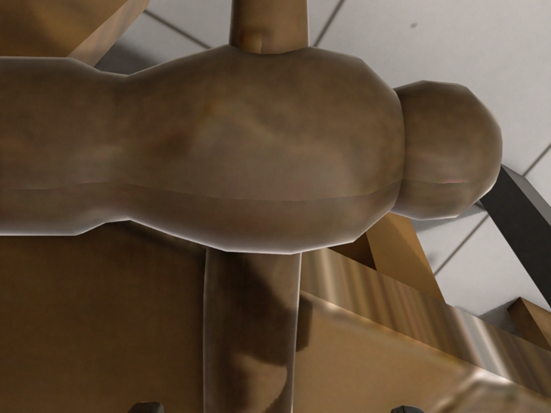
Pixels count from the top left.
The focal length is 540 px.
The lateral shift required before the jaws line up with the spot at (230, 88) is 6 mm to the left.
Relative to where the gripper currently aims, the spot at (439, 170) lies 24 mm to the right and 49 mm up.
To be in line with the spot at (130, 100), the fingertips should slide 21 mm to the left.
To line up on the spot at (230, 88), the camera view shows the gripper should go up.
